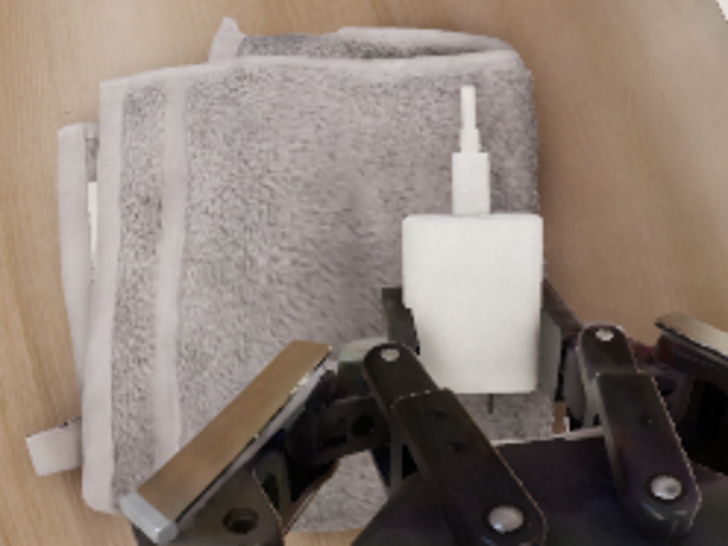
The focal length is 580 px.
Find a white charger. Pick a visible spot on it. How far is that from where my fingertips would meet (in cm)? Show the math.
Where the fingertips would meet: at (462, 309), depth ≈ 16.9 cm
White charger: at (462, 256), depth ≈ 14.6 cm
Ahead = object depth - fingertip depth = 14.6 - 16.9 = -2.3 cm
Right of the fingertips ≈ -0.6 cm
Down from the fingertips ≈ -1.8 cm
Total distance = √(ahead² + right² + down²) = √((-2.3)² + (-0.6)² + (-1.8)²) = 3.0 cm
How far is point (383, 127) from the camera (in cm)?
20.6
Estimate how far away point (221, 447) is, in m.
0.089
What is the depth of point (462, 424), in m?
0.090
